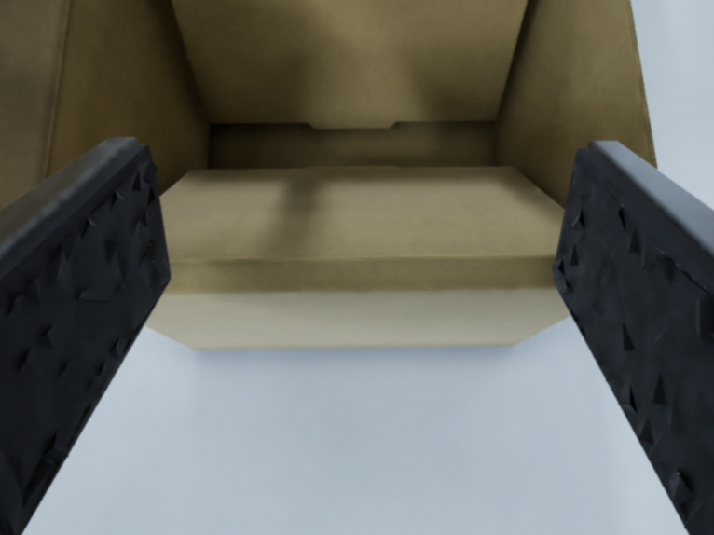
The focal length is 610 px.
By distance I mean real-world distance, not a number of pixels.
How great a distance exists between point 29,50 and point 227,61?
0.07 m

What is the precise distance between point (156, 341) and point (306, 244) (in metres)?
0.10

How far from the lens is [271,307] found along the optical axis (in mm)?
124

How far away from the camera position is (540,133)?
0.566ft

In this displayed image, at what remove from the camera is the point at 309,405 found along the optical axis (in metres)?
0.19

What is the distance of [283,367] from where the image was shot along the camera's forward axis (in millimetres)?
189

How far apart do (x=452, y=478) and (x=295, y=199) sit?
0.10m

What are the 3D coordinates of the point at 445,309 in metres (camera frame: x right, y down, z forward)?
(0.019, 0.009, 0.130)

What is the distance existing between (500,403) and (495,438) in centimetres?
1.1

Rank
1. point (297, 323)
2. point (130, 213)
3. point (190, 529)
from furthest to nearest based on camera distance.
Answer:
point (190, 529)
point (297, 323)
point (130, 213)

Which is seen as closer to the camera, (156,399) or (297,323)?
(297,323)

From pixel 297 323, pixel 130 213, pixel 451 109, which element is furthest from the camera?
pixel 451 109

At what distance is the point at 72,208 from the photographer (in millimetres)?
67

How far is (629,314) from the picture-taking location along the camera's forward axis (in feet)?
0.22

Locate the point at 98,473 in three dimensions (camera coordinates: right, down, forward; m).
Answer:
(-0.076, 0.061, 0.181)

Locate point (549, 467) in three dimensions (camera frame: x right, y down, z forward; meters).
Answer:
(0.057, 0.060, 0.181)

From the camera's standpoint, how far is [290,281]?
11.0 centimetres

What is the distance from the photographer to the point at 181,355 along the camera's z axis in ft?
0.62

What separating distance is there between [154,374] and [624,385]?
0.502 ft

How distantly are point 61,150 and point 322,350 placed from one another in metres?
0.10

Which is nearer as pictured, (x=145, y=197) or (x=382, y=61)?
(x=145, y=197)

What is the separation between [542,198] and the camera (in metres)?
0.15

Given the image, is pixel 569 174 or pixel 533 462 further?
pixel 533 462
